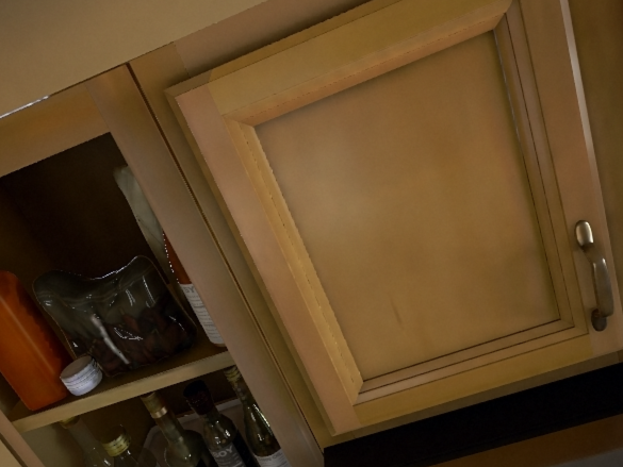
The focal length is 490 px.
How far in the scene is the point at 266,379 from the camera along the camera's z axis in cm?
55.2

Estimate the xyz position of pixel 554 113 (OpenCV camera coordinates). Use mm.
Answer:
(203, -101, 415)

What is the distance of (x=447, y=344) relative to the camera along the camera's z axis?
0.519 m

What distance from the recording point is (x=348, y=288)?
1.613ft

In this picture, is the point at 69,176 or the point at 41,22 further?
the point at 69,176

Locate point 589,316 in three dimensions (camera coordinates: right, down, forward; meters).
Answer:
(0.274, 0.082, 0.494)

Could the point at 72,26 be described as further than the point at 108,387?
No

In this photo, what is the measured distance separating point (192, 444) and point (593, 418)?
476 millimetres

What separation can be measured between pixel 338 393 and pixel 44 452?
428 mm

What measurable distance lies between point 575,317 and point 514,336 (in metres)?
0.060

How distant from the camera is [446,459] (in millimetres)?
517

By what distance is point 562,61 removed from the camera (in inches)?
15.69

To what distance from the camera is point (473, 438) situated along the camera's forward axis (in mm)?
524

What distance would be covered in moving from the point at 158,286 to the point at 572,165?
17.75 inches

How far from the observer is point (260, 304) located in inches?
20.13

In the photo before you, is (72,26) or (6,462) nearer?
(72,26)

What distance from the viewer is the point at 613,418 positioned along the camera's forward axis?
48.9 cm
